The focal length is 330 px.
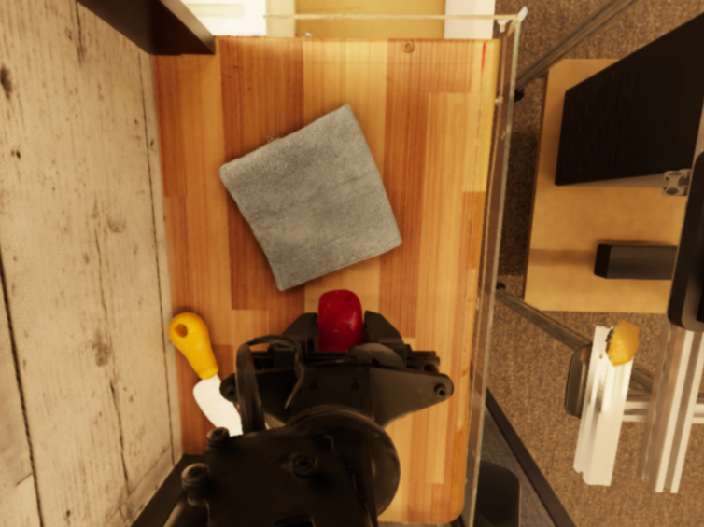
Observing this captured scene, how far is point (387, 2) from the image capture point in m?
0.318

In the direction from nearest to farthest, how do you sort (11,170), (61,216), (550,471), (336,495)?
(336,495) → (11,170) → (61,216) → (550,471)

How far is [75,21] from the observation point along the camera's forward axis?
0.571ft

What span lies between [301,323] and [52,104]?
165 mm

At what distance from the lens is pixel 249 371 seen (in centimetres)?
9.7

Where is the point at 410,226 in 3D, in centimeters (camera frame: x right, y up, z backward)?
(4.4, 2.8, -25.1)

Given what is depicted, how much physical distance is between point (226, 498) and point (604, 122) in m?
0.603

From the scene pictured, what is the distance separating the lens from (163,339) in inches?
10.05

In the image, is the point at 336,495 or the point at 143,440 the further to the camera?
the point at 143,440

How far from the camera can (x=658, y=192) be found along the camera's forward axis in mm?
584

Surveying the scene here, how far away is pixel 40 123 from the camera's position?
0.156m

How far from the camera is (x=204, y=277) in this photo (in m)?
0.261

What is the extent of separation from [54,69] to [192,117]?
8.5 cm

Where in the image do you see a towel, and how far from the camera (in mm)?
(315, 185), 238 mm

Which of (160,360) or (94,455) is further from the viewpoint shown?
(160,360)

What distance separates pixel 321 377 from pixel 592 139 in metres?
0.557

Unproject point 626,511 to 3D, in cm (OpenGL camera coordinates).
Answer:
(73.6, -66.4, -88.4)

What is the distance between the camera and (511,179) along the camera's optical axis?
75.1 centimetres
